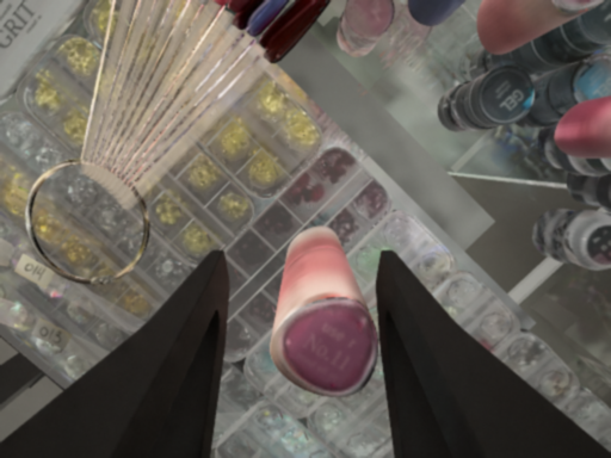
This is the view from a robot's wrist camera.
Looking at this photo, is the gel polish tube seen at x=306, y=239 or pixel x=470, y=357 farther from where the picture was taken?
The gel polish tube seen at x=306, y=239.
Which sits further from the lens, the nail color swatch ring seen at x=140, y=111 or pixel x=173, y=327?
The nail color swatch ring seen at x=140, y=111.
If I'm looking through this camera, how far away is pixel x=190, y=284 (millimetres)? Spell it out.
Eighty-nine millimetres.
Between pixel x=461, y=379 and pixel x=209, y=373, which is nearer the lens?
Pixel x=461, y=379.
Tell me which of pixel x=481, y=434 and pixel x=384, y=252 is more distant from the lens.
Pixel x=384, y=252.
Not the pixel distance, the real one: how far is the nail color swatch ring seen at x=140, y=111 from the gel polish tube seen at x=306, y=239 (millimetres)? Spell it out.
Eighty-seven millimetres.
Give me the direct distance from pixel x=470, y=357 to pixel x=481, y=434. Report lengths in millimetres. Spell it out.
Sixteen millimetres.
